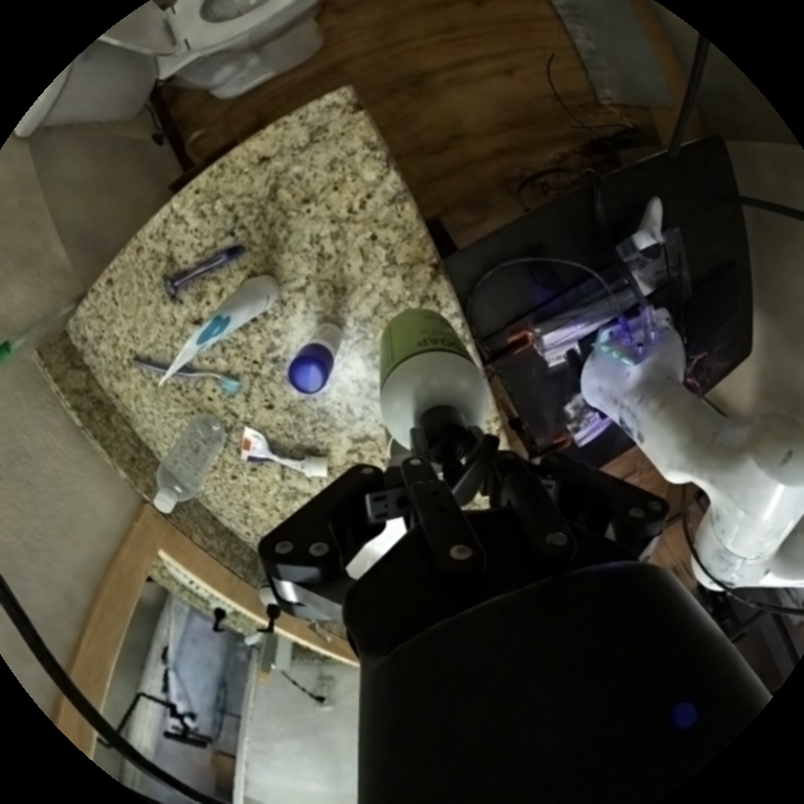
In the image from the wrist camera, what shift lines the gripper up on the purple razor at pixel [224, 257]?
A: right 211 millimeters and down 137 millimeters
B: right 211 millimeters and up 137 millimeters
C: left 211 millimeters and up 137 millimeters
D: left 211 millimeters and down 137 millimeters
C
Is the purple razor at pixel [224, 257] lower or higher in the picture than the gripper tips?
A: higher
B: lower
A
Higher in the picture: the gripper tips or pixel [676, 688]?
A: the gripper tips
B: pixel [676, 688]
A
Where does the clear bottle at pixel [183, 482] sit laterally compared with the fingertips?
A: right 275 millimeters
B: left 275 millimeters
B
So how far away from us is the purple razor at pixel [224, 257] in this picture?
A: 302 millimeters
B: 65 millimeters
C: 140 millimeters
A
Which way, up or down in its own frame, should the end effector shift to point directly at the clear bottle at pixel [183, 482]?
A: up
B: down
B
